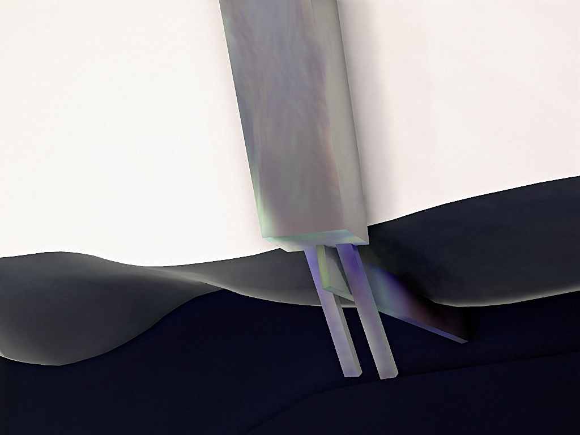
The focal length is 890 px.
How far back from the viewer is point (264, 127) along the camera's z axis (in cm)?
32.5

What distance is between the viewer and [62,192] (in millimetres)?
400

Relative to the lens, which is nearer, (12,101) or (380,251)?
(380,251)

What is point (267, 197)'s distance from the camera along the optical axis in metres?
0.32

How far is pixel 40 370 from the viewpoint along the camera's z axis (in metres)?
0.53

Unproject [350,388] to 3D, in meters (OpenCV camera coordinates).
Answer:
(0.028, 0.077, 0.404)

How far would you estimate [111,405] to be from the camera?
48.9 centimetres

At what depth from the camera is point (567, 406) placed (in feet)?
1.14

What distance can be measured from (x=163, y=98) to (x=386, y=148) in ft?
0.37

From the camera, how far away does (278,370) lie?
17.13 inches

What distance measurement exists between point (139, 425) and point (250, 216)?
18.5 centimetres

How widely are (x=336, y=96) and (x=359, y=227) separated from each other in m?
0.05

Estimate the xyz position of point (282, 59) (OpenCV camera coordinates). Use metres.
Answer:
(-0.003, -0.058, 0.328)

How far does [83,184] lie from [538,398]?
0.21 meters

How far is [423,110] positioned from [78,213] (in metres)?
0.16

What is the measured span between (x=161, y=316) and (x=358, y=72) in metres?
0.21

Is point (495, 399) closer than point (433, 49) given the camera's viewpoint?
No

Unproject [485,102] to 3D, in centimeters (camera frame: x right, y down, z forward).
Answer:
(6.6, -3.9, 30.1)

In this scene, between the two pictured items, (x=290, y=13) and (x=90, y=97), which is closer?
(x=290, y=13)

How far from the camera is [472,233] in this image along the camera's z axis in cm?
32.1

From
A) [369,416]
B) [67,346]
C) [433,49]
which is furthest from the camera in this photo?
[67,346]

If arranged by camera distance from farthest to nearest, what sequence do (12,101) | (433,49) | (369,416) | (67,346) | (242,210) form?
(67,346), (12,101), (369,416), (242,210), (433,49)

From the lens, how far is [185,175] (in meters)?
0.36
